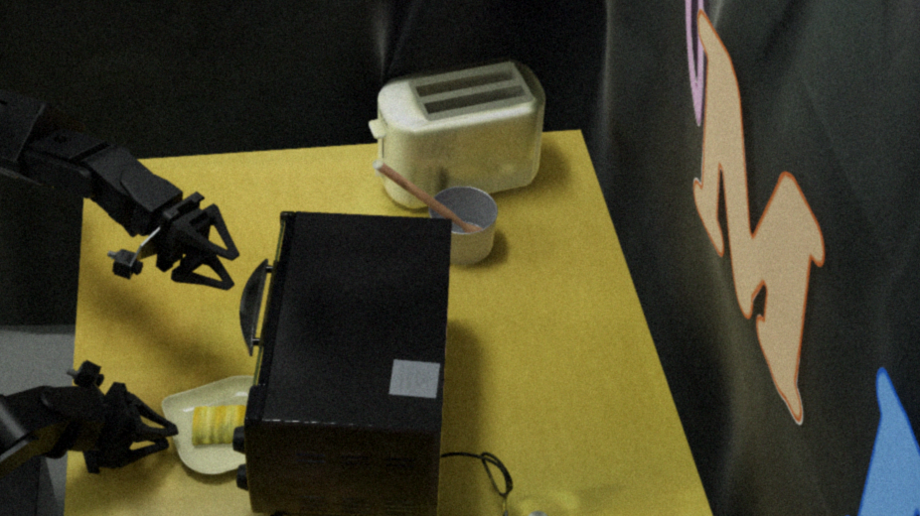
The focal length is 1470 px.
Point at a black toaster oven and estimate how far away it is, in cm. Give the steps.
Position in the image: (335, 316)
Endpoints: (255, 369), (443, 378)
Size in pixels = sqrt((443 - 255)^2 + (378 - 369)^2) = 188 px
True size ≈ 22.5 cm
Distance = focal length * true size / size in pixels = 1470 * 22.5 / 188 = 175.9 cm
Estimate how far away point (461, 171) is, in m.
2.22
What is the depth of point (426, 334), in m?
1.80
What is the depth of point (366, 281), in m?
1.86
